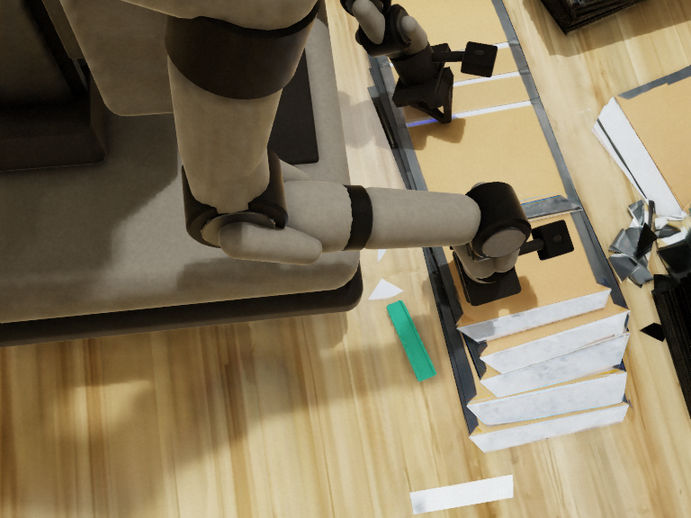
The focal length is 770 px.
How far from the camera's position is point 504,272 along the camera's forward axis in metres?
0.913

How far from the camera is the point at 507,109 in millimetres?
1155

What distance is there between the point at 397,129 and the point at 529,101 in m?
0.209

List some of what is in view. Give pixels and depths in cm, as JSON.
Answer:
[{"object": "white strip", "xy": [505, 491], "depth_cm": 97.9}, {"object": "gray tape scraps", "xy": [636, 263], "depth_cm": 108.8}]

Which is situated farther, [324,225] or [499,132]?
[499,132]

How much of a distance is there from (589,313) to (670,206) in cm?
21.9

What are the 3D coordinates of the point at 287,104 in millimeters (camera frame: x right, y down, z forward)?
(-68, -182, 906)

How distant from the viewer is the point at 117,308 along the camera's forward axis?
0.860 m

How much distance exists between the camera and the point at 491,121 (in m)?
1.144

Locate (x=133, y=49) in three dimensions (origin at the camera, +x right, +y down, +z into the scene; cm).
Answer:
(-18.5, -18.3, 67.2)

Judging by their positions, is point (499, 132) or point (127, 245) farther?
point (499, 132)

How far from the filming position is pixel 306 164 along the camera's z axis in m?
0.889

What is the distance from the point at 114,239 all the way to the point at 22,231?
9.9 centimetres

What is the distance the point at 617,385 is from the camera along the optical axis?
103.2cm

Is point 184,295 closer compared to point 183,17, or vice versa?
point 183,17

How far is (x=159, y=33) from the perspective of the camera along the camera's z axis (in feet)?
2.153

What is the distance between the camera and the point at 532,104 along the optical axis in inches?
45.62

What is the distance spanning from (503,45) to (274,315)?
0.575 metres
